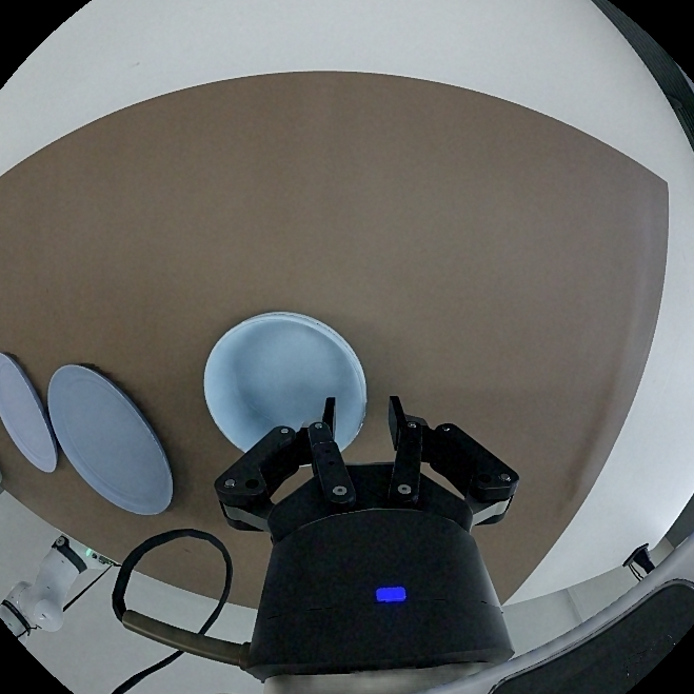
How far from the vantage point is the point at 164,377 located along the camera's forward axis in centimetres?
26.2

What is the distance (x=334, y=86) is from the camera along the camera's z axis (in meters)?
0.182

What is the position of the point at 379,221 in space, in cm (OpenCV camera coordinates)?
(2.5, -9.6, 21.7)

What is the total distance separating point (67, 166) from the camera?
7.62 inches

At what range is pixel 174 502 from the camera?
1.045 feet

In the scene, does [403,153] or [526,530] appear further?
[526,530]

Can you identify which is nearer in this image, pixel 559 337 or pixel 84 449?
pixel 559 337

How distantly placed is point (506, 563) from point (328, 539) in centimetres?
47.9

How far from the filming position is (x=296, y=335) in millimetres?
231

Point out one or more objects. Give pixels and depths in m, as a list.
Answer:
- lavender-blue plate (31, 434): 0.307 m

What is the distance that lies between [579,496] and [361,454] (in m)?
0.332

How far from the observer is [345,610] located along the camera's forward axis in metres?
0.046

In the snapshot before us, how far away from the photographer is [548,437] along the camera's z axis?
27.0 centimetres

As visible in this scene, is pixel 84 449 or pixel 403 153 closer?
pixel 403 153

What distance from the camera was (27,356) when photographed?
0.873 feet

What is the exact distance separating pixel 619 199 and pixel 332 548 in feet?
1.210

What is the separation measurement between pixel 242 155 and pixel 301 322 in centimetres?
15.2

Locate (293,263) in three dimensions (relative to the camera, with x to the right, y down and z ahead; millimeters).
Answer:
(-42, -65, 228)
